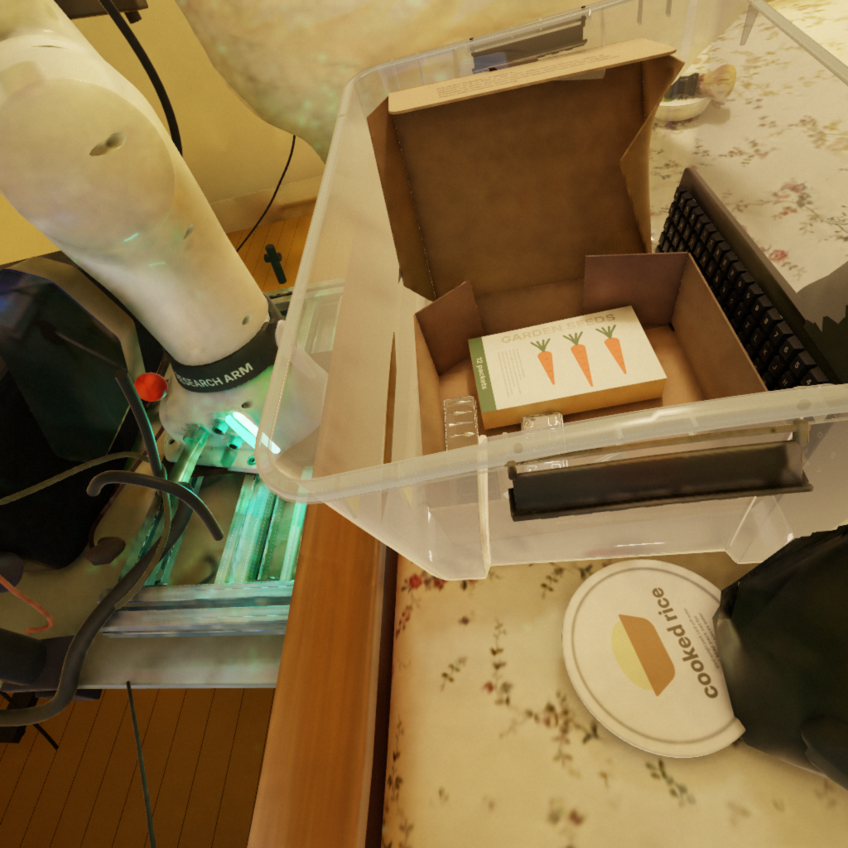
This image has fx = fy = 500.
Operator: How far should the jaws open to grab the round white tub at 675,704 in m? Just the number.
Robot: 0.105
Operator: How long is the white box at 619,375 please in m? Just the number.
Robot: 0.188
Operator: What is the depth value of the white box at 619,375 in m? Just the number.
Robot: 0.512
